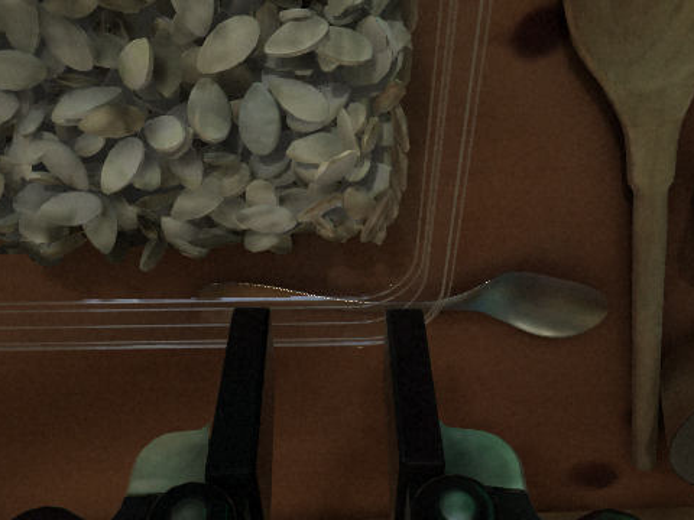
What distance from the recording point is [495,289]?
1.016ft

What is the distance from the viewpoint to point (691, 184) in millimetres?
282

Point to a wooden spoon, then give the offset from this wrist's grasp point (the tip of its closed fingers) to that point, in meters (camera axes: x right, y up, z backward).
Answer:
(665, 44), offset (0.105, 0.085, -0.095)

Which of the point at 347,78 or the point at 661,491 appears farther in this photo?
the point at 661,491

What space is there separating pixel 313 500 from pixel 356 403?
8.7 centimetres

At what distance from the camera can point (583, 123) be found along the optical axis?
0.263 m

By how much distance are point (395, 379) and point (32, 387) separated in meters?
0.274

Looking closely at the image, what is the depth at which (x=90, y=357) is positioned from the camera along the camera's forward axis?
32.9 centimetres

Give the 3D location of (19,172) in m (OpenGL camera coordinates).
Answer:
(-0.096, 0.026, -0.212)

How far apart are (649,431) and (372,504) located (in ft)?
0.506

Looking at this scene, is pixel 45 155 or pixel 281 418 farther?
pixel 281 418

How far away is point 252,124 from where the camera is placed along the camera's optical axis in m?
0.203

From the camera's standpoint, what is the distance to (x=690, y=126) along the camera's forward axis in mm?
265

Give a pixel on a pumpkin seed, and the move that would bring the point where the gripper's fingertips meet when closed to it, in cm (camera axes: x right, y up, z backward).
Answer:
(208, 101), offset (-3.4, 5.9, -5.8)

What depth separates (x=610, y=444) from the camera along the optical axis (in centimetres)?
38.7

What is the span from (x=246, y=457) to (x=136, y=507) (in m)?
0.017

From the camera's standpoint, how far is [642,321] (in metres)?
0.313

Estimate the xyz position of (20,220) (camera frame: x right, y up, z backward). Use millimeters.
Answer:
(-100, 12, -223)

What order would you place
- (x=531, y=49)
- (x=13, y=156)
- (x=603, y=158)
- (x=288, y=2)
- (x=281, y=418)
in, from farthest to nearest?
1. (x=281, y=418)
2. (x=603, y=158)
3. (x=531, y=49)
4. (x=13, y=156)
5. (x=288, y=2)
